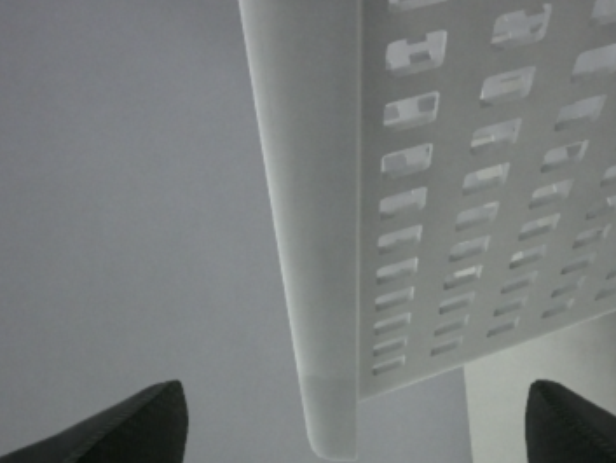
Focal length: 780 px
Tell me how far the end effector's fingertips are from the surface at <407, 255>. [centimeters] 2 cm
